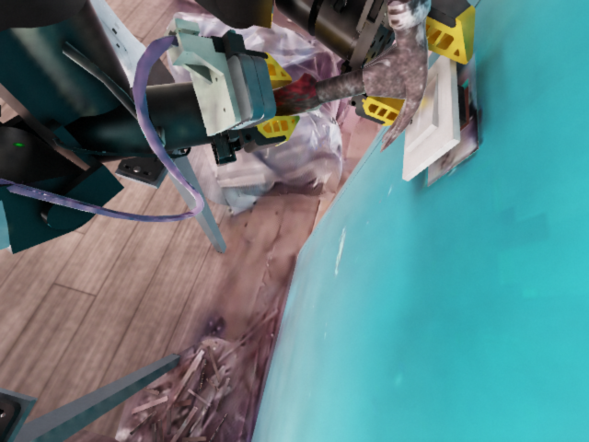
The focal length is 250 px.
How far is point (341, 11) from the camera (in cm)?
23.7
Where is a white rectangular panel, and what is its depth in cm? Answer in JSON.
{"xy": [442, 88], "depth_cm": 21.6}
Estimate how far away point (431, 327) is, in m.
0.184
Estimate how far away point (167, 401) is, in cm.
109.4
